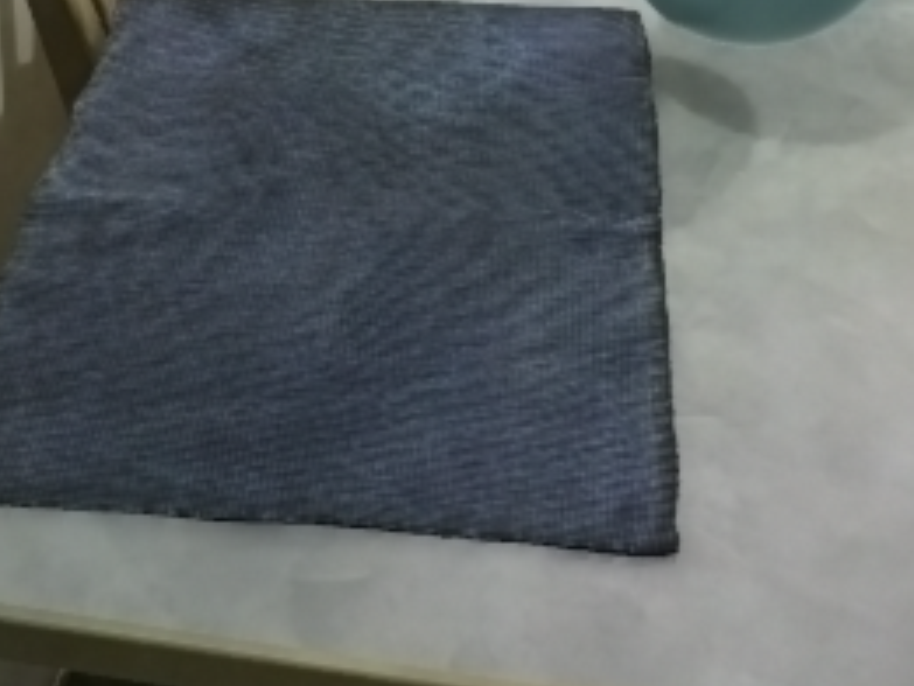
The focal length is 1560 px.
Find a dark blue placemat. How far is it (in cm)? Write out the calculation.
Pixel: (267, 194)
Opposite edges: (17, 238), (664, 285)
Size in pixels = √((664 − 17)² + (285 − 238)²) = 649 px
True size ≈ 32.9 cm
Depth = focal length × true size ÷ size in pixels = 1560 × 32.9 ÷ 649 = 79.1 cm
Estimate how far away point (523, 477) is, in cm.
68.3
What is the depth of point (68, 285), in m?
0.778
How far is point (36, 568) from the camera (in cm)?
65.6
